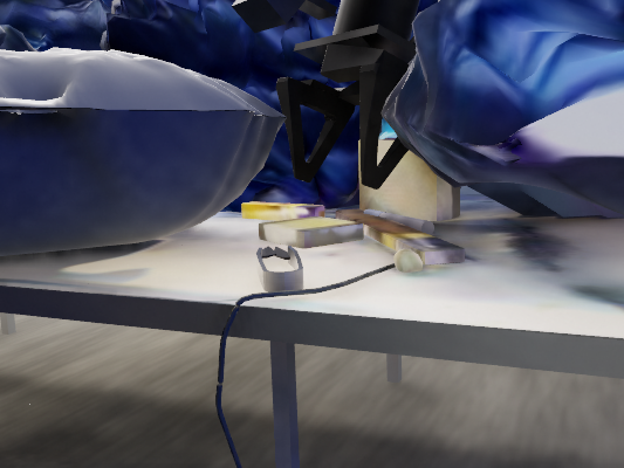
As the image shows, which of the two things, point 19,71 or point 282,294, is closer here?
point 282,294

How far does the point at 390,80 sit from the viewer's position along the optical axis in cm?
42.9

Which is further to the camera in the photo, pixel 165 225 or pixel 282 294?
pixel 165 225

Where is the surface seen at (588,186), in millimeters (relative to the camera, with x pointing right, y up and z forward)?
(102, 17, 240)

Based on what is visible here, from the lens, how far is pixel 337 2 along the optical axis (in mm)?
649

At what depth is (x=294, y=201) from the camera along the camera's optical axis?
663mm

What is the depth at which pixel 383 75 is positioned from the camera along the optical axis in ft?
1.393

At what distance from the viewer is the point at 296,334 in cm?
30.1

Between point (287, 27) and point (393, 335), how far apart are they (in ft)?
1.444

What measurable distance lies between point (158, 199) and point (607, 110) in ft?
0.810

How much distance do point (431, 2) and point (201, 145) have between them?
0.359 meters

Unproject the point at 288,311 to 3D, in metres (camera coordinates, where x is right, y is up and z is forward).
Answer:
(-0.010, -0.034, 0.292)

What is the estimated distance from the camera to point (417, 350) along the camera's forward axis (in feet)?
0.917

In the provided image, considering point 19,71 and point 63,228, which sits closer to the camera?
point 19,71

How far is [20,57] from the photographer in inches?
14.69

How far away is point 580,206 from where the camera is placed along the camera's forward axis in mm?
535

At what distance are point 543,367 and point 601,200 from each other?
6.9 centimetres
